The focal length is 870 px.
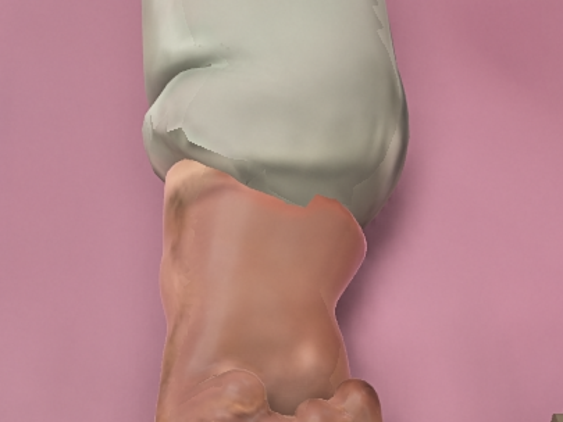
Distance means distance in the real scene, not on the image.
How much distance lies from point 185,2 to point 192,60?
1.1cm

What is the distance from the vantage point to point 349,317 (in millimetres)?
178

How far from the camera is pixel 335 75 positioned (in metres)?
0.154

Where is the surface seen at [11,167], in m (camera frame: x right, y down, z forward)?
(-0.061, -0.010, 0.196)

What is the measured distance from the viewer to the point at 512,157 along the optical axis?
0.199 m

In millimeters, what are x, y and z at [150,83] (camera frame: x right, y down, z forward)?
(-25, -24, 167)

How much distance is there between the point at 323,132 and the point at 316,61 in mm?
13

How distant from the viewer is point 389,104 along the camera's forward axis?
16.0 centimetres

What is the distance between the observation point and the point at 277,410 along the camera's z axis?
5.72 inches

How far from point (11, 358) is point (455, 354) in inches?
3.51

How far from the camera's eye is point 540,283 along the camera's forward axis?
0.182 m

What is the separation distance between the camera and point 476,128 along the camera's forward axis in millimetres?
203

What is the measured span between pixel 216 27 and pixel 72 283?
0.063m

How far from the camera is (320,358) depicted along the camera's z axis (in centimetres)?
14.9

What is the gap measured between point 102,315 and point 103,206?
0.027 meters

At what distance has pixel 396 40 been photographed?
0.217 metres

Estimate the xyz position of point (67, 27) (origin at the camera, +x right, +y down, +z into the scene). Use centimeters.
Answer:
(-5.3, -4.6, 21.8)

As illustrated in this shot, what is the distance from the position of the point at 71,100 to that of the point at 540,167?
0.359ft
